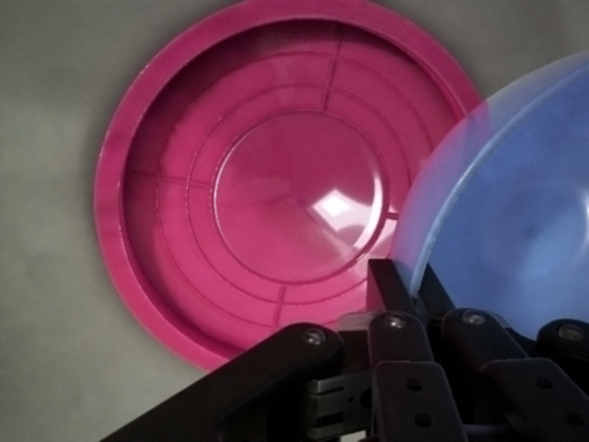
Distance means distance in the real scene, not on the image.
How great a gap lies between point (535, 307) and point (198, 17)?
179 mm

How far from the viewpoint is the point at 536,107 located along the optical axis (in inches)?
5.31

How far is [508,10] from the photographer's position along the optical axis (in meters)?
0.252

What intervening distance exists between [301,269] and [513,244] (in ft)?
0.317

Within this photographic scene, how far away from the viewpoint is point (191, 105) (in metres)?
0.241

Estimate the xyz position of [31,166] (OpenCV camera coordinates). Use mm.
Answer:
(-110, -23, 240)

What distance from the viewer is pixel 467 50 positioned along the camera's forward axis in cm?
25.5

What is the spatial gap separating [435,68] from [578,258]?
0.095 meters

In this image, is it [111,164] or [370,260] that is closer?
[370,260]

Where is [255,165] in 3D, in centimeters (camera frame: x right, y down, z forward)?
(-1.7, -2.5, 25.4)

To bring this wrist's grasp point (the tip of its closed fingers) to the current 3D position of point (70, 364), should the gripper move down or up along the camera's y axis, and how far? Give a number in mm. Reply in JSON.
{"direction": "down", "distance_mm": 48}

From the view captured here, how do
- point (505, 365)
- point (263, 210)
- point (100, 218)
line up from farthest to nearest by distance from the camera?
point (263, 210) > point (100, 218) > point (505, 365)

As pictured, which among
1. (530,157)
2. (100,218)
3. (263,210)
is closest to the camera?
(530,157)

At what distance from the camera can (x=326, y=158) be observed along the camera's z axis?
0.258 m

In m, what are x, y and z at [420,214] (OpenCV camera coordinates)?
(0.033, -0.002, 0.151)

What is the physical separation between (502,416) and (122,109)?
17.8 centimetres

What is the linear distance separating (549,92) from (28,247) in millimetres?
215

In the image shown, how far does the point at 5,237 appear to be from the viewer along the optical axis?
0.248 metres

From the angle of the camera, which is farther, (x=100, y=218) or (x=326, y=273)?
(x=326, y=273)

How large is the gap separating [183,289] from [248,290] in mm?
30

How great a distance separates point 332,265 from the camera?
275 millimetres

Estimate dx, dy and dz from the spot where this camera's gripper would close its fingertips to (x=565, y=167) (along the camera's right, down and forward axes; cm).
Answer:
(7.1, -4.0, 4.6)

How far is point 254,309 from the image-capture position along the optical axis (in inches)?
10.85

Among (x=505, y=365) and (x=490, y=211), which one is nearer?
(x=505, y=365)

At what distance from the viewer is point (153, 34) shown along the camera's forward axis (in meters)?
0.232

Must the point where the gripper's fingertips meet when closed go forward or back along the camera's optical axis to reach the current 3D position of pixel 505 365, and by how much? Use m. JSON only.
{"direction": "back", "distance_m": 0.071}

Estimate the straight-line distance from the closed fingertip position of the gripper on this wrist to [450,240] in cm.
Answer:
5.5
